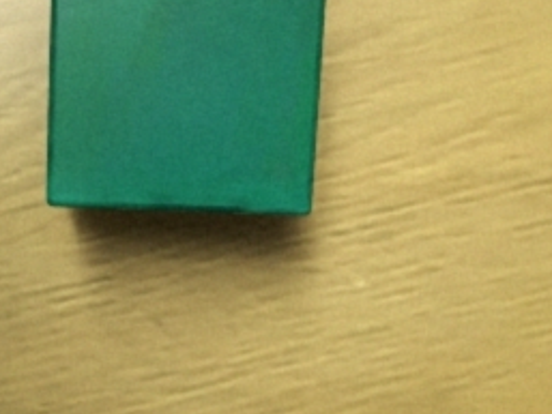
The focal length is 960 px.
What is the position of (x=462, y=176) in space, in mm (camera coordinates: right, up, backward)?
(45, 7, -241)

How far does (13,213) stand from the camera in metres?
0.223

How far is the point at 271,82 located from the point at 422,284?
0.084 metres

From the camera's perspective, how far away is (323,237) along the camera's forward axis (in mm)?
237

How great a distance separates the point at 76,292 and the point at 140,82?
7.2 centimetres

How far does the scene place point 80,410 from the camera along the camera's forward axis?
23.1 centimetres

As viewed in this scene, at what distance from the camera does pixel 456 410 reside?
0.248 m

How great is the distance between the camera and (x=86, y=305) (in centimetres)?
22.8

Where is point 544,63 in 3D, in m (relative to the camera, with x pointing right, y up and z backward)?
(0.063, 0.034, -0.241)

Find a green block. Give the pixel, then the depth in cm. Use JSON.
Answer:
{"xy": [177, 104], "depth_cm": 17.7}

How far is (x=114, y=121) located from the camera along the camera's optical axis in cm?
17.5

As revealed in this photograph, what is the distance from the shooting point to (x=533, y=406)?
0.823ft

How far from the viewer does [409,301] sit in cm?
24.2
